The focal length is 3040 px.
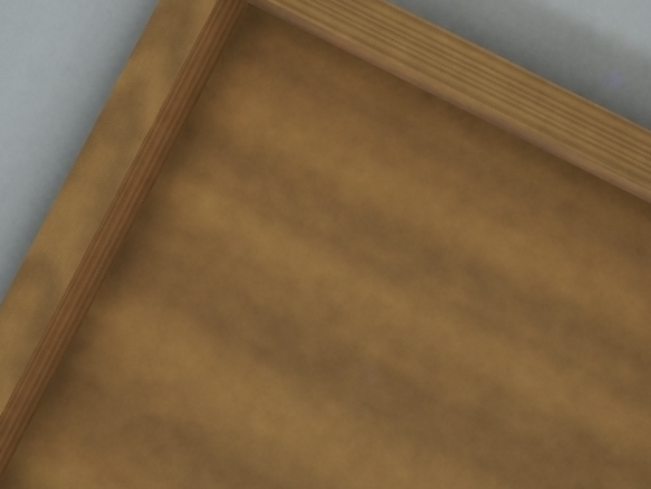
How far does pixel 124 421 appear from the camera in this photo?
47.2cm

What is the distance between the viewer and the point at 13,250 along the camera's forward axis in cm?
48.7

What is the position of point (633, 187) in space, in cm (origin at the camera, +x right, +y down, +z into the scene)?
(4.6, -0.9, 45.2)

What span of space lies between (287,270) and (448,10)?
0.049 meters

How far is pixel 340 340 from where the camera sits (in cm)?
46.8

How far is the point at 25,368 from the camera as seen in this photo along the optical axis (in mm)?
458

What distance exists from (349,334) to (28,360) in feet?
0.162

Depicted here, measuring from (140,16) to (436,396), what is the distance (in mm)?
79

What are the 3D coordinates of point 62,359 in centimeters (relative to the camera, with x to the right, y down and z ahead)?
(-4.1, 1.8, 47.5)

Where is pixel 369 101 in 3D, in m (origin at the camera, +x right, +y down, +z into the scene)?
(0.007, -0.022, 0.471)

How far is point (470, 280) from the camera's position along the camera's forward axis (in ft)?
1.527

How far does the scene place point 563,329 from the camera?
1.516 feet

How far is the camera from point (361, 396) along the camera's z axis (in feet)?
1.529

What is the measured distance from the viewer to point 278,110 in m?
0.474

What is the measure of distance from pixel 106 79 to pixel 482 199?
0.066m

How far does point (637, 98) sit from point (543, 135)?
29 mm

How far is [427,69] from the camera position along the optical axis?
0.453m

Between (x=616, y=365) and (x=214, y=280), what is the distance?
0.064m
